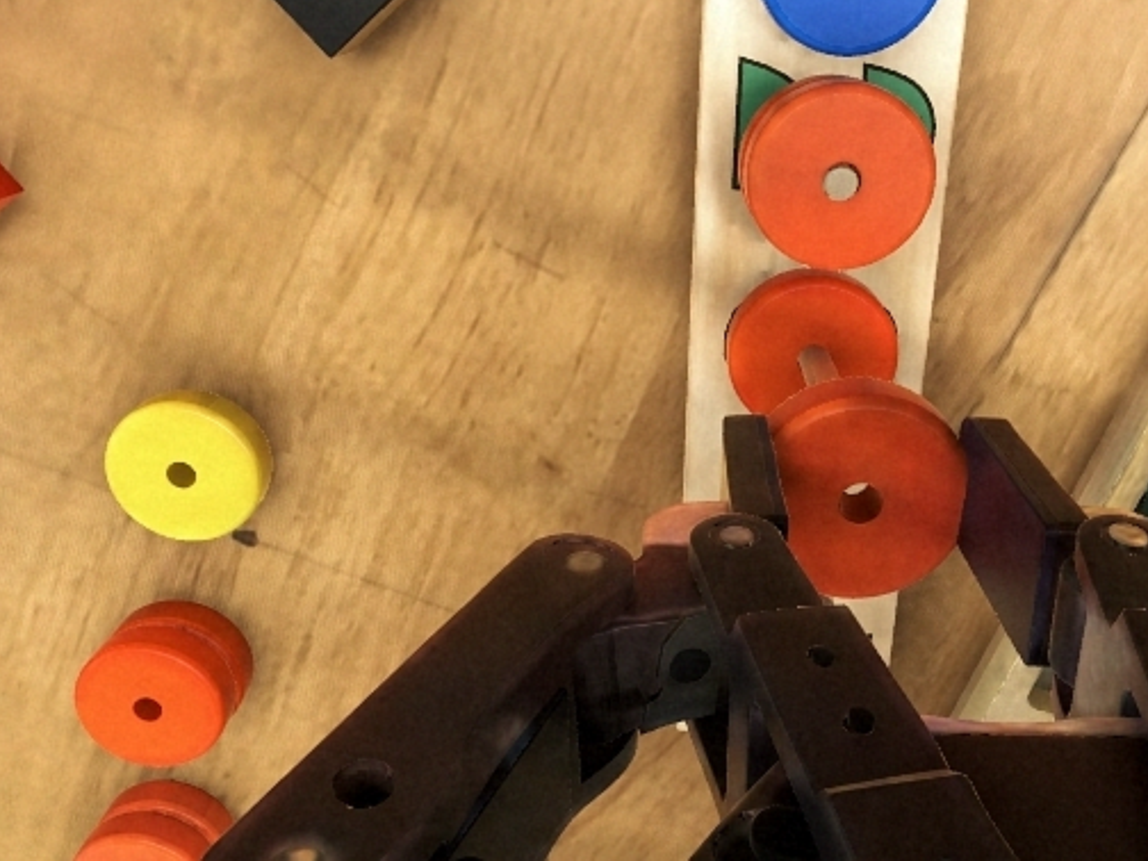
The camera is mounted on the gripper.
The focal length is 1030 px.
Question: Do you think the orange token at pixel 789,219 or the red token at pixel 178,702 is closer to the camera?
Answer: The orange token, it seems.

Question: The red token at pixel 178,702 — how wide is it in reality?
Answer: Maybe 36 millimeters.

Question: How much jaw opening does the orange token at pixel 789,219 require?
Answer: Close to 37 millimeters.

